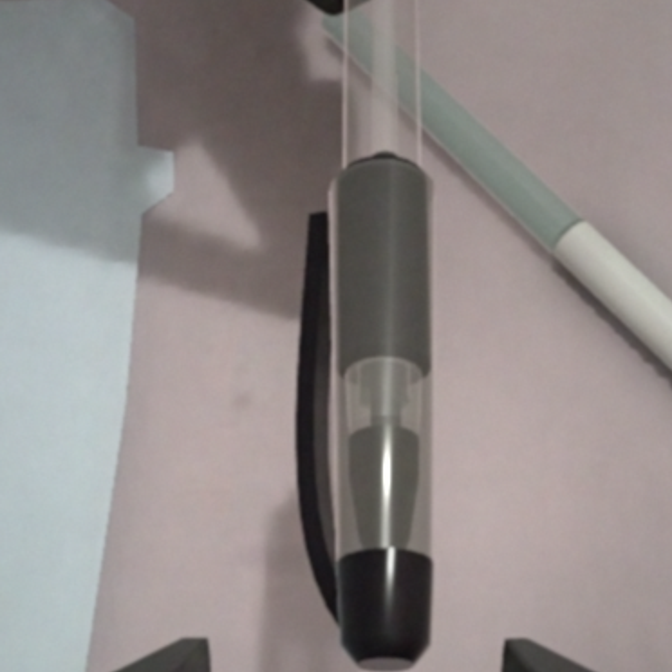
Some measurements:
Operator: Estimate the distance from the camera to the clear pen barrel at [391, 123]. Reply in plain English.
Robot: 151 millimeters from the camera.
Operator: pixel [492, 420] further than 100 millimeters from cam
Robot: Yes.
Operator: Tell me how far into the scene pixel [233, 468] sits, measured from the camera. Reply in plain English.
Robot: Approximately 213 millimeters.
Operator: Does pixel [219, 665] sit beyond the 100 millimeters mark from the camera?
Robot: Yes.
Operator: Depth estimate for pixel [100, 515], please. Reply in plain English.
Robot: Around 206 millimeters.
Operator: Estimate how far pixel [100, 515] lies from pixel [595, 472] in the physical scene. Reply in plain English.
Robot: Around 87 millimeters.
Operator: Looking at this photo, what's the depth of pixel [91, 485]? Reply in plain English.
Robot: Roughly 209 millimeters from the viewpoint.
